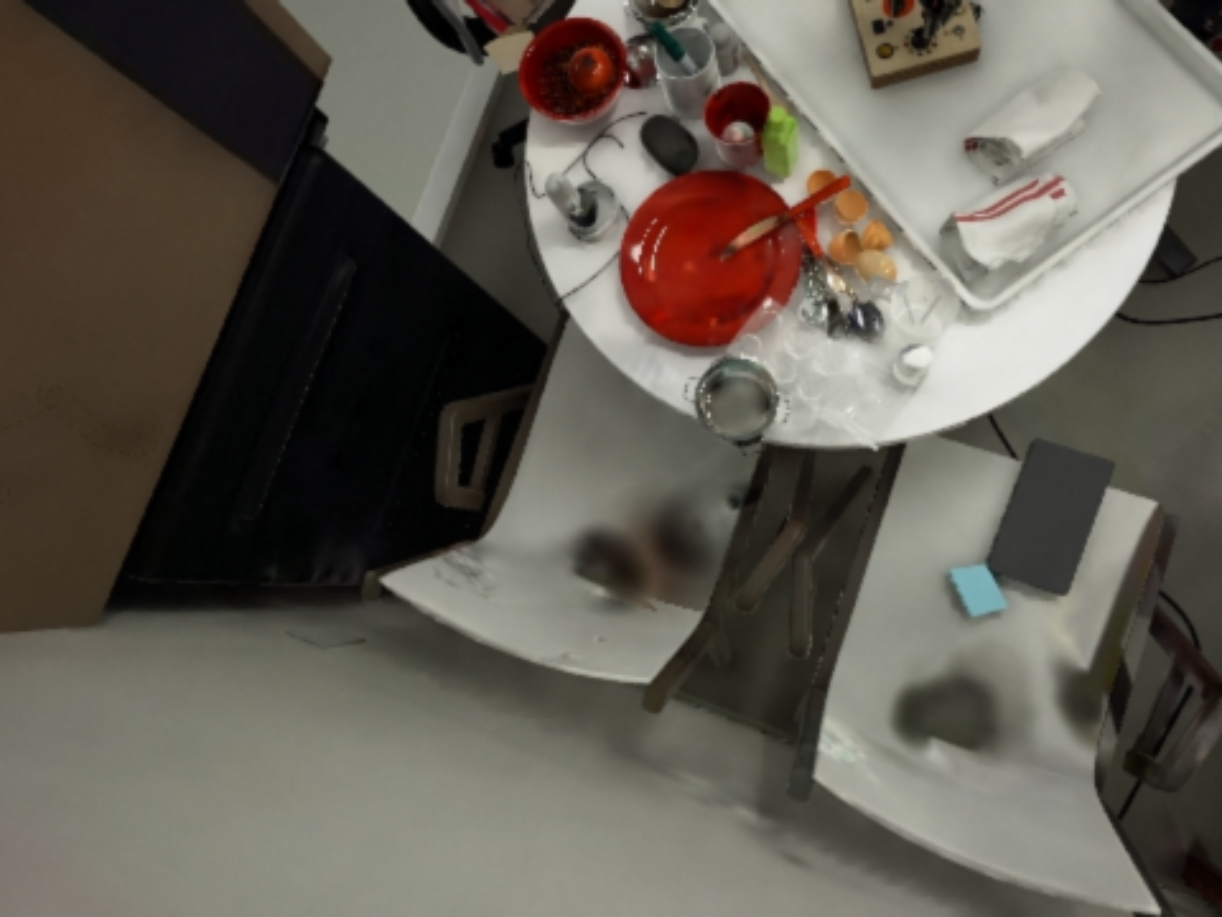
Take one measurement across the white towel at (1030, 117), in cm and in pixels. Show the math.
Actual span ~ 9.3 cm
Edge pixels: (1013, 94), (1055, 150)
Span in the image = sqrt((1055 - 1013)**2 + (150 - 94)**2) = 70 px
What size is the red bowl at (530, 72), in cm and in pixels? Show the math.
Actual span ~ 15.4 cm
Edge pixels: (519, 71), (626, 71)
Span in the image = 626 - 519 = 107 px
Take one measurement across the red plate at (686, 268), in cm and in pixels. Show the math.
Actual span ~ 25.8 cm
Edge pixels: (631, 308), (786, 202)
Span in the image = sqrt((786 - 631)**2 + (308 - 202)**2) = 188 px
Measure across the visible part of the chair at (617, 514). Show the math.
Actual span ~ 54.1 cm
Edge pixels: (438, 443), (740, 563)
Span in the image = sqrt((740 - 438)**2 + (563 - 443)**2) = 325 px
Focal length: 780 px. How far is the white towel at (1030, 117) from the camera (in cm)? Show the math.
Distance from the camera = focal length * actual span / span in the image = 780 * 9.3 / 70 = 103.6 cm
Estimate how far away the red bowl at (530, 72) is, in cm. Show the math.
Distance from the camera = focal length * actual span / span in the image = 780 * 15.4 / 107 = 112.3 cm
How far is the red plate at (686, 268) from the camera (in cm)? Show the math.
Distance from the camera = focal length * actual span / span in the image = 780 * 25.8 / 188 = 107.0 cm
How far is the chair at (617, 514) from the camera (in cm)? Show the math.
Distance from the camera = focal length * actual span / span in the image = 780 * 54.1 / 325 = 129.8 cm
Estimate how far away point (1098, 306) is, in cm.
102.0
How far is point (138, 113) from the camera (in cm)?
79.7
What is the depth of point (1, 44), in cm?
66.8
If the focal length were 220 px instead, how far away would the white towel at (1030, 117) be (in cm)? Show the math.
Distance from the camera = focal length * actual span / span in the image = 220 * 9.3 / 70 = 29.2 cm
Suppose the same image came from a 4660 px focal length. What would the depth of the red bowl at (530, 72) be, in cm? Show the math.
Distance from the camera = focal length * actual span / span in the image = 4660 * 15.4 / 107 = 670.7 cm
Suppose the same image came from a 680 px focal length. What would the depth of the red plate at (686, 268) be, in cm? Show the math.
Distance from the camera = focal length * actual span / span in the image = 680 * 25.8 / 188 = 93.3 cm
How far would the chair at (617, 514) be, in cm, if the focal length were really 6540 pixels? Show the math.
Distance from the camera = focal length * actual span / span in the image = 6540 * 54.1 / 325 = 1088.7 cm
